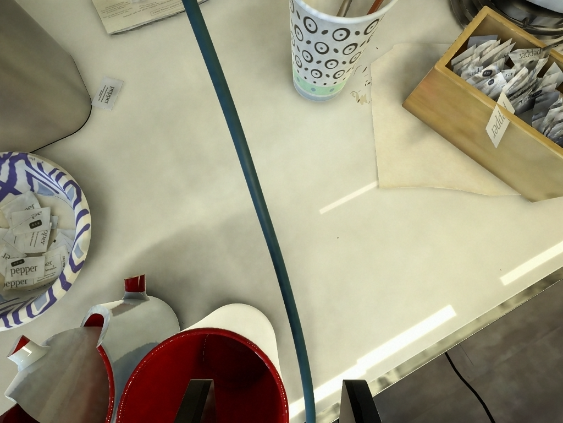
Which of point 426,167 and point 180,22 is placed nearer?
point 426,167

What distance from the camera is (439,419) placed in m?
1.00

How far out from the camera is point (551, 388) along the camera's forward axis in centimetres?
103.0

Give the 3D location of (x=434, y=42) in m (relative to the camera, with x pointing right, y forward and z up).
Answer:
(0.187, 0.301, 0.206)

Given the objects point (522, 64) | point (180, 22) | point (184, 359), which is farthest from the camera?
point (180, 22)

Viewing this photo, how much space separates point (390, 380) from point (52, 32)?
0.57 meters

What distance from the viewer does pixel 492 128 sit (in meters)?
0.21

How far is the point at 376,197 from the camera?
26.5 cm

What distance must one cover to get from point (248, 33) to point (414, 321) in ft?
1.22

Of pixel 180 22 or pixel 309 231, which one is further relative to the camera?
pixel 180 22

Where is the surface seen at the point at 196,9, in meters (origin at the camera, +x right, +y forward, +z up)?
(-0.050, 0.144, 0.118)

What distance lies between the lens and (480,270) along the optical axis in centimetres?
25.3

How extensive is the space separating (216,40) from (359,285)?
0.32m

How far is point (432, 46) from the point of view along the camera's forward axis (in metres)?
0.30

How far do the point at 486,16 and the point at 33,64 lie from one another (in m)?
0.41

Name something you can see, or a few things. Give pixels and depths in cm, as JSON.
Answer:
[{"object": "packet", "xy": [23, 268], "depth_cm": 23.7}, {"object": "power cable", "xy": [203, 38], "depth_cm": 14.6}, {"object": "pepper sachets", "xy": [57, 258], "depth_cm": 24.1}, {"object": "paper towel sheet", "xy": [396, 76], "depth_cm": 29.0}]

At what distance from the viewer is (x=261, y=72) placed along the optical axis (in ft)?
0.95

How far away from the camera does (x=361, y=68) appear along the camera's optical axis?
292mm
